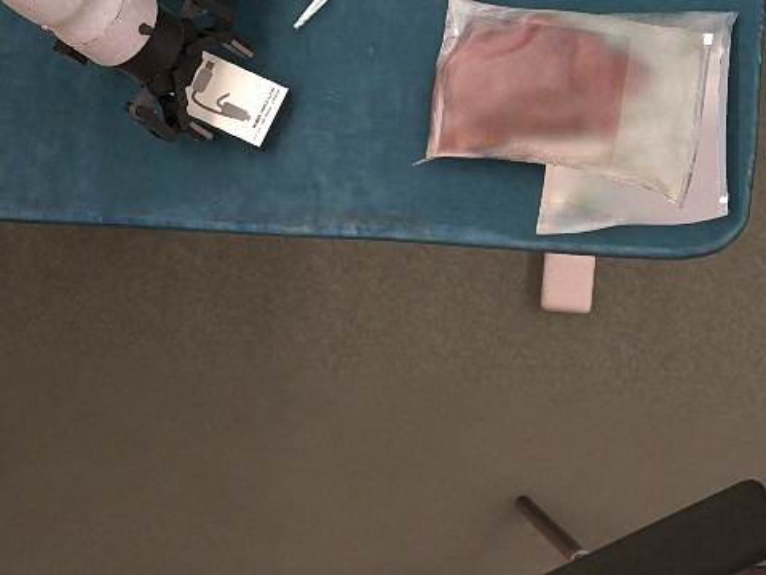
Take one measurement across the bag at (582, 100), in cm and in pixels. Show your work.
Physical size: about 27.9 cm
Edges: (434, 76), (701, 121)
Apparent size = sqrt((701 - 434)^2 + (121 - 76)^2) = 271 px
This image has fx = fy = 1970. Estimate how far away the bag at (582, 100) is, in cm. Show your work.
Depth = focal length * physical size / apparent size = 1970 * 27.9 / 271 = 202.8 cm
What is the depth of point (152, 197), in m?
2.037
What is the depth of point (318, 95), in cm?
204.6
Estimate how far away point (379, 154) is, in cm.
203.3
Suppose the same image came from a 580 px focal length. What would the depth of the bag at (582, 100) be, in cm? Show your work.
Depth = focal length * physical size / apparent size = 580 * 27.9 / 271 = 59.7 cm
